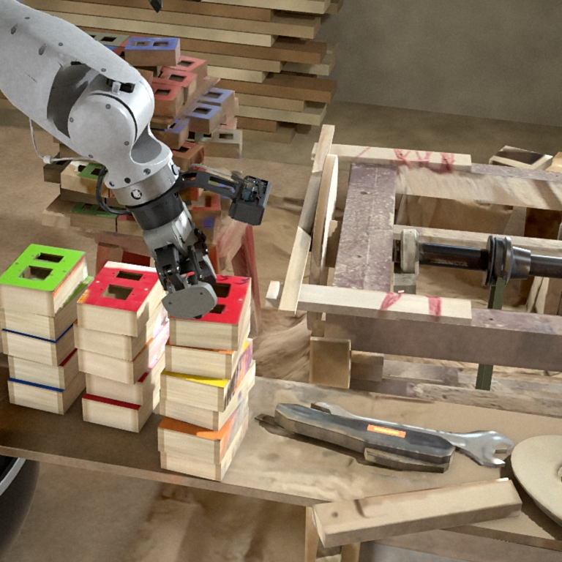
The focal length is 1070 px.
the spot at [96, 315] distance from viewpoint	1.36 m
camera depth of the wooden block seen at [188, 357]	1.28 m
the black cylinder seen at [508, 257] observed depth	1.81 m
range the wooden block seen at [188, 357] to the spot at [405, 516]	0.32 m
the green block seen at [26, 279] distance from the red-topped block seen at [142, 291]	0.15 m
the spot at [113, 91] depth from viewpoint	1.13 m
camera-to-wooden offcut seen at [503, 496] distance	1.32 m
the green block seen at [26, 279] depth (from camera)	1.40 m
